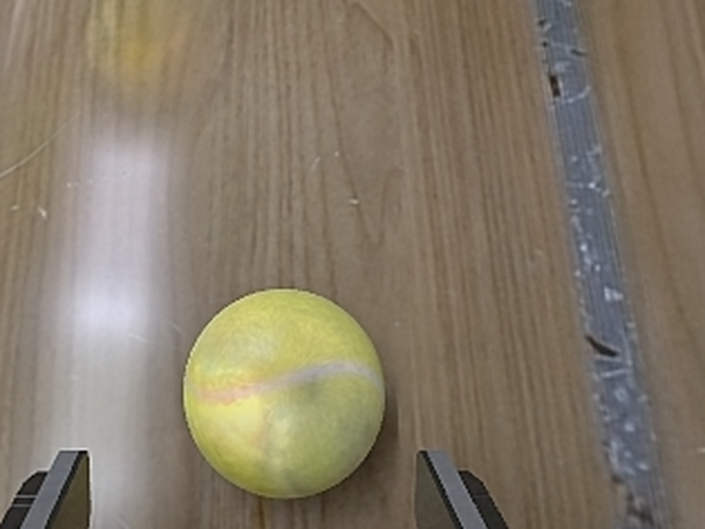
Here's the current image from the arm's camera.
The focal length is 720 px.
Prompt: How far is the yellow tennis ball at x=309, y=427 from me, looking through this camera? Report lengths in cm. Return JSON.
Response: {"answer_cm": 21.3}

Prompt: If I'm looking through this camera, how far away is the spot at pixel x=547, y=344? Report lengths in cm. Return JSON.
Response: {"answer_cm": 29.4}

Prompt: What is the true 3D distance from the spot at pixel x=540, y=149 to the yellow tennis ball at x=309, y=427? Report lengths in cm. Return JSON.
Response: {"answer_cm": 16.7}

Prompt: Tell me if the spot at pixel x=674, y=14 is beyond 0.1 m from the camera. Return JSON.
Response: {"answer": true}

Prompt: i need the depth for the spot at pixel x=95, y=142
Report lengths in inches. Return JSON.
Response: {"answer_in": 11.5}

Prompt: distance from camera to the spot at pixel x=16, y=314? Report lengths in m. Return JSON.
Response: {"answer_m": 0.271}

